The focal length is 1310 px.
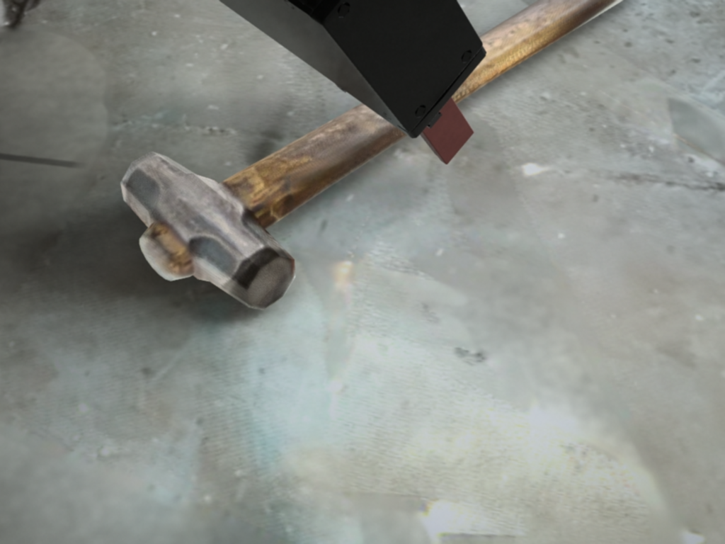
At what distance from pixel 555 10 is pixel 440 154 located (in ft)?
0.401

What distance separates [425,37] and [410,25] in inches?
0.44

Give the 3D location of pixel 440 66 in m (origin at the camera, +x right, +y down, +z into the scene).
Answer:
(0.028, -0.075, 0.478)

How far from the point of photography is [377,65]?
0.452 meters

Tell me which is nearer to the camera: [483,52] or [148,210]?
[483,52]

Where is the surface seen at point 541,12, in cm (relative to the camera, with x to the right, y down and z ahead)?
(8.8, -12.8, 64.5)

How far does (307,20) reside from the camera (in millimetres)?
434

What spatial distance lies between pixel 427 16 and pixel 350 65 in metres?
0.033

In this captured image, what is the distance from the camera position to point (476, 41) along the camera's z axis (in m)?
0.485

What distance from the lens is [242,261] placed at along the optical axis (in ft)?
1.725

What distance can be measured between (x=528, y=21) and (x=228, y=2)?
170 mm

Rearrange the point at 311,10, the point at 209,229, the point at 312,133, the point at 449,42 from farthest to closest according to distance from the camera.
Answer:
1. the point at 312,133
2. the point at 209,229
3. the point at 449,42
4. the point at 311,10

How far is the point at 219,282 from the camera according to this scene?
1.761 ft

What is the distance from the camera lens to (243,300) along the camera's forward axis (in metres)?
0.531

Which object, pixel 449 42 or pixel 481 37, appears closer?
pixel 449 42

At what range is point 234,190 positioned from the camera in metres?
0.554

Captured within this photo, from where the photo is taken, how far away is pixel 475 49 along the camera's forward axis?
1.599 feet
